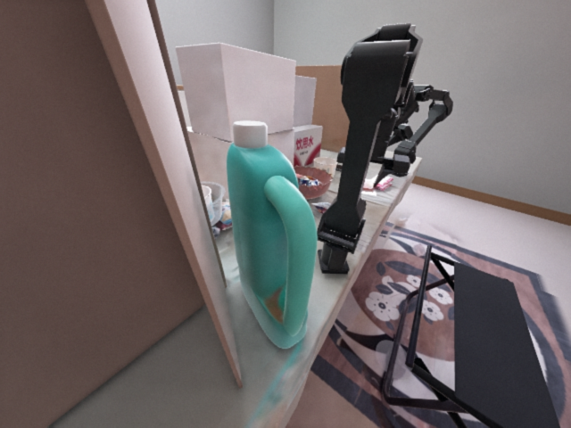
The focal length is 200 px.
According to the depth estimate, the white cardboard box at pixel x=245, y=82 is 53.8 centimeters from the camera.
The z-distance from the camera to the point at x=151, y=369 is 28.4 centimeters.
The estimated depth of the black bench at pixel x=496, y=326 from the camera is 55.4 centimeters.
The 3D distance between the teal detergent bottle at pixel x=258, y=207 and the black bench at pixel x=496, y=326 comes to 78.6 centimeters.
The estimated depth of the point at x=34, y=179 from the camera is 15.4 centimeters.
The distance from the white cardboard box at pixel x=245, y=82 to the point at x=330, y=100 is 86.4 centimeters.
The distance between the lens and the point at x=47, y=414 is 22.6 centimeters.
